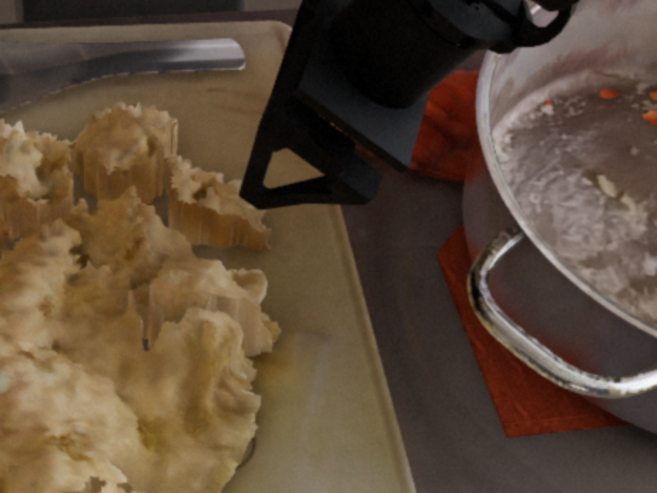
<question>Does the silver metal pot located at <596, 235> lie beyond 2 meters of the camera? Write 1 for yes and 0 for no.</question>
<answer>0</answer>
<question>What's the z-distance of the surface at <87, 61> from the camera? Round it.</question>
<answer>I'd say 0.90 meters.</answer>
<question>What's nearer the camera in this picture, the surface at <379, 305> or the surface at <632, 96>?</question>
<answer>The surface at <379, 305> is in front.</answer>
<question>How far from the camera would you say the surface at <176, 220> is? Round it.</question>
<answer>Roughly 0.82 meters from the viewpoint.</answer>
